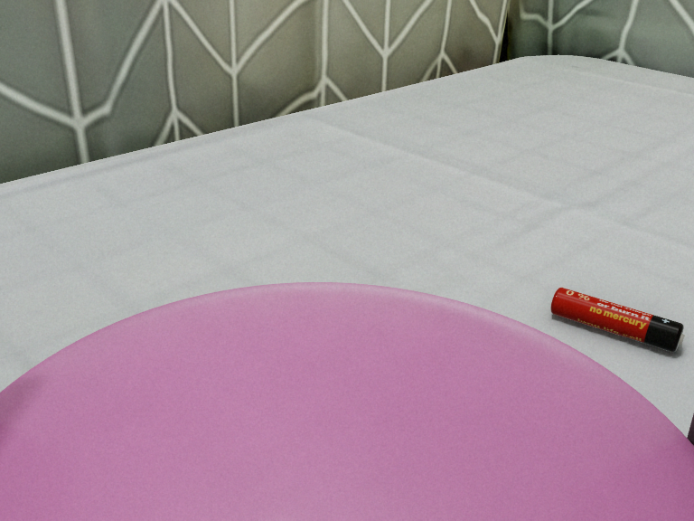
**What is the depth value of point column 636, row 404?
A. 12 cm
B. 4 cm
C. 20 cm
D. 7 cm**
D. 7 cm

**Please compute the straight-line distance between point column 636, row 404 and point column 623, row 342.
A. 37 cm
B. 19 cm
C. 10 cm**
B. 19 cm

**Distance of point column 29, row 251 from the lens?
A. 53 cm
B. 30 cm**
B. 30 cm

